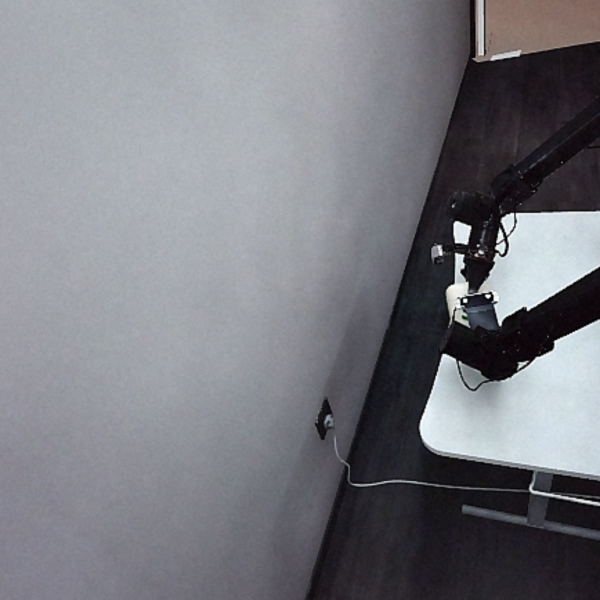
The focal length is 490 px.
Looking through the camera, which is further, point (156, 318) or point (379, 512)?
point (379, 512)

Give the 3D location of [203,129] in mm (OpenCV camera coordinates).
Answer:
(-152, -271, 774)

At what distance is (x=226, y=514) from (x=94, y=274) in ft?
1.794

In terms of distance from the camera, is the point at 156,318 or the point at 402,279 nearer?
the point at 156,318

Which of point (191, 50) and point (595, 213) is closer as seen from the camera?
point (191, 50)

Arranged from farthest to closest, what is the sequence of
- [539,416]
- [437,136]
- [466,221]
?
[437,136] → [466,221] → [539,416]

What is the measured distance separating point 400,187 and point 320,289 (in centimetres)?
91.7

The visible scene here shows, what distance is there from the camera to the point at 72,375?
57.7 centimetres

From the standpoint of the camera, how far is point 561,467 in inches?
31.23

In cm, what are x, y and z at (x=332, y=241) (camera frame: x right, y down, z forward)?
(8.8, -16.0, 132.5)

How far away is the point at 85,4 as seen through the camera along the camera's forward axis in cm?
55.7

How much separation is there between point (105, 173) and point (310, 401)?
2.688 feet

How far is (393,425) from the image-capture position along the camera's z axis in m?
1.675

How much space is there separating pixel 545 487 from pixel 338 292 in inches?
27.87

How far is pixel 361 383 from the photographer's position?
1.665 metres

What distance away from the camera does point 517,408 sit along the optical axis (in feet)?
2.911

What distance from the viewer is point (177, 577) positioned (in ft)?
2.593

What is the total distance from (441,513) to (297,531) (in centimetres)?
46.2

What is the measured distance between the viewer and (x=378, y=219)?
5.647ft

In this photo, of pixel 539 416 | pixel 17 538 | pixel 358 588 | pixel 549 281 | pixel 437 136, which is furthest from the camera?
pixel 437 136

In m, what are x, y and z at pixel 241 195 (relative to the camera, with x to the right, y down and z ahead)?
(-0.107, -0.190, 0.888)

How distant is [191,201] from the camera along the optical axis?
75.8 centimetres

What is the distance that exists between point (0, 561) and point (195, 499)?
34.4cm
